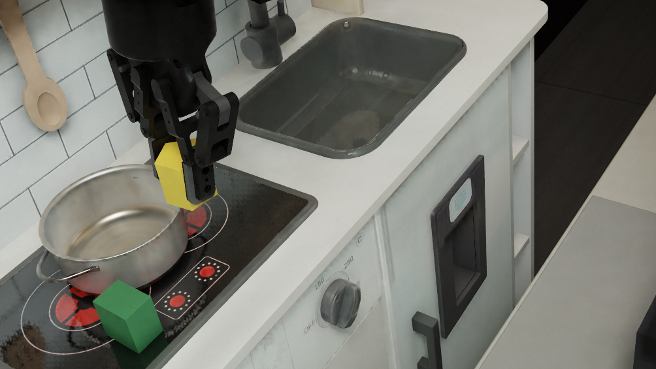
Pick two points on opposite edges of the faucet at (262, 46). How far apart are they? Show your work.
Real size ≈ 6.0 cm
Opposite edges: (257, 69), (270, 17)
Size in pixels = √((270 - 257)² + (69 - 17)²) = 54 px
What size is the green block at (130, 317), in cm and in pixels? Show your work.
Real size ≈ 5.3 cm
Opposite edges: (104, 290), (152, 340)
Size in pixels = √((152 - 104)² + (340 - 290)²) = 69 px
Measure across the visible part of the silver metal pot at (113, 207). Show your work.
Real size ≈ 11.8 cm
Opposite edges: (40, 240), (186, 219)
Size in pixels = √((186 - 40)² + (240 - 219)²) = 148 px
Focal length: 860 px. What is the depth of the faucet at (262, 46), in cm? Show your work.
Distance from the camera = focal length · real size / size in pixels = 860 · 6.0 / 54 = 95.6 cm
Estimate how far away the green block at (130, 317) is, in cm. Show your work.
Distance from the camera = focal length · real size / size in pixels = 860 · 5.3 / 69 = 66.1 cm
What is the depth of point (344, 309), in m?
0.749
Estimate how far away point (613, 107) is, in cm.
173.8
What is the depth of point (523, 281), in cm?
125.7
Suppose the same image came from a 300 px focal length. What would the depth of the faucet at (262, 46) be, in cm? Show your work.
Distance from the camera = focal length · real size / size in pixels = 300 · 6.0 / 54 = 33.3 cm
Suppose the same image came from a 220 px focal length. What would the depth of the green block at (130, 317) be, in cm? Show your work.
Distance from the camera = focal length · real size / size in pixels = 220 · 5.3 / 69 = 16.9 cm
